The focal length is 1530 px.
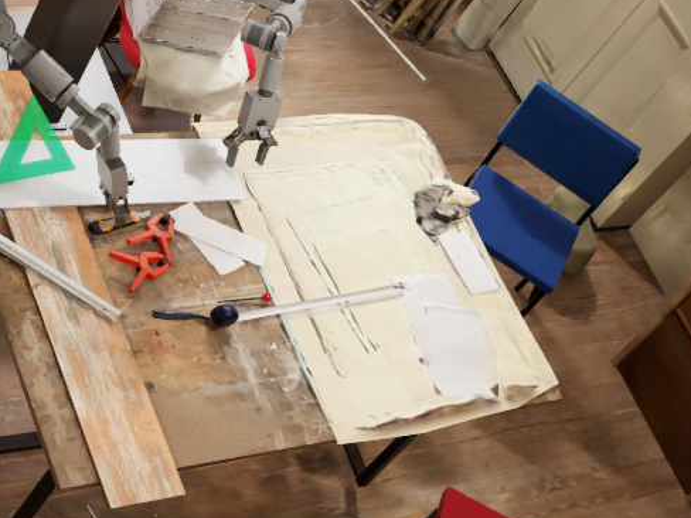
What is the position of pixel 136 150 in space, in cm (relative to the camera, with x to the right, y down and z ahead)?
(-53.2, -27.6, 390.3)

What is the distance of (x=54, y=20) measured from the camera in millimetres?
3878

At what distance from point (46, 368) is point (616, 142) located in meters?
2.099

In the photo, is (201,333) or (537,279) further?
(537,279)

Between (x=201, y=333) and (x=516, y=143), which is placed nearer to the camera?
(x=201, y=333)

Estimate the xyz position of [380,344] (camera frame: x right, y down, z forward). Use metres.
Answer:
(0.088, 0.218, 3.898)

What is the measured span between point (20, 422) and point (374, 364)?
997 mm

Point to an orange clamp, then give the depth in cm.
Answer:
(162, 268), 370.3 cm

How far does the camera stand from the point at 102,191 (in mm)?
3691

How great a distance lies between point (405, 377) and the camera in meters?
3.875

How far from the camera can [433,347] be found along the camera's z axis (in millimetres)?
3973

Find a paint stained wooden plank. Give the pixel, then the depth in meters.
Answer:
(84, 341), 3.486 meters

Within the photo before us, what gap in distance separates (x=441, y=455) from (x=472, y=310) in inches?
30.47

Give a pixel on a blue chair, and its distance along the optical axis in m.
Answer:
(554,132), 4.795 m

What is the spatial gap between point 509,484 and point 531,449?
0.604ft

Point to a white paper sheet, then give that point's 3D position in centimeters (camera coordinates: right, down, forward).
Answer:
(466, 355), at (31.6, 25.3, 400.5)

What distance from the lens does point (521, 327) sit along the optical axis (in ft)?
13.683

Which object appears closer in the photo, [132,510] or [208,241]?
[208,241]

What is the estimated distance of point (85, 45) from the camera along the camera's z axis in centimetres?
396.3

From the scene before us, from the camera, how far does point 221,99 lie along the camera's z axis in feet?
15.092

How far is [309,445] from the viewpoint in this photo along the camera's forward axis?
11.905ft
